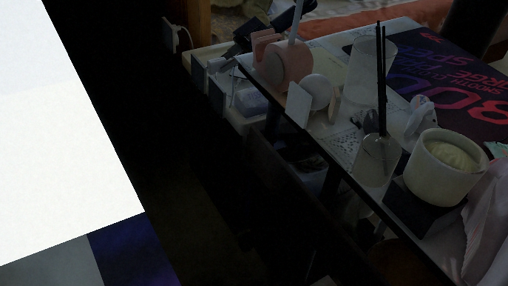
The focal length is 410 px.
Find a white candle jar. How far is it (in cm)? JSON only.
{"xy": [448, 171], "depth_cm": 53.7}
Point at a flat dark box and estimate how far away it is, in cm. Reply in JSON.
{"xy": [421, 214], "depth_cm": 58.5}
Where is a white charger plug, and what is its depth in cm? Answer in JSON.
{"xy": [215, 64], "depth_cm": 116.0}
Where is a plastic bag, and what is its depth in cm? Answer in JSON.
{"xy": [491, 220], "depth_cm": 49.6}
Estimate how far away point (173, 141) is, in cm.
178.7
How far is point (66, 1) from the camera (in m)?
2.63
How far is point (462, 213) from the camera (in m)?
0.64
